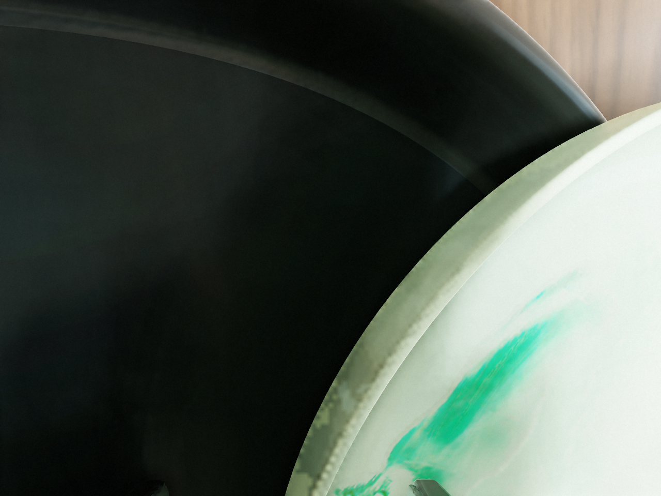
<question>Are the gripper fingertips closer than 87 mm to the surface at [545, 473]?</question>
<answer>Yep</answer>
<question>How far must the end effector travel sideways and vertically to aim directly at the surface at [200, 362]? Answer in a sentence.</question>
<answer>The alignment correction needed for the surface at [200, 362] in the end effector's frame is 14 mm to the left and 19 mm up.</answer>
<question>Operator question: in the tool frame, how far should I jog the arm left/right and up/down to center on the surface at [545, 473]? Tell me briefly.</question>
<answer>It's 55 mm to the right and 24 mm down.</answer>
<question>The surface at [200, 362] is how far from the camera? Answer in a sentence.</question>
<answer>In this image, the depth of the surface at [200, 362] is roughly 97 mm.</answer>
